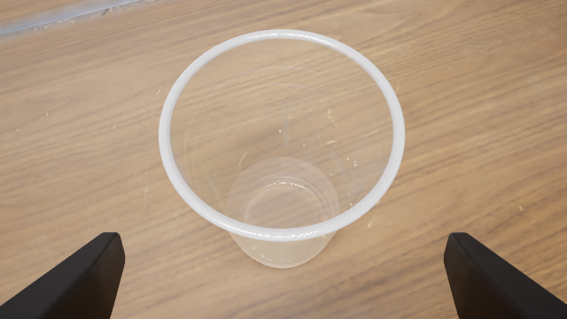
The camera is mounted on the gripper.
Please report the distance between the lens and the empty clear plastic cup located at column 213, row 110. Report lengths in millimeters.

Somewhere near 198 millimeters.

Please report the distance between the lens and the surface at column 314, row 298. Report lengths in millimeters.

Somewhere near 250 millimeters.

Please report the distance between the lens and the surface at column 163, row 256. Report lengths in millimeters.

Somewhere near 262 millimeters.

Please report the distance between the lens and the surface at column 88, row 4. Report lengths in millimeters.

Somewhere near 362 millimeters.

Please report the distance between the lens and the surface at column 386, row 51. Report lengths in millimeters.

Somewhere near 338 millimeters.

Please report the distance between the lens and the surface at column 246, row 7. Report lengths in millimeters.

Somewhere near 360 millimeters.

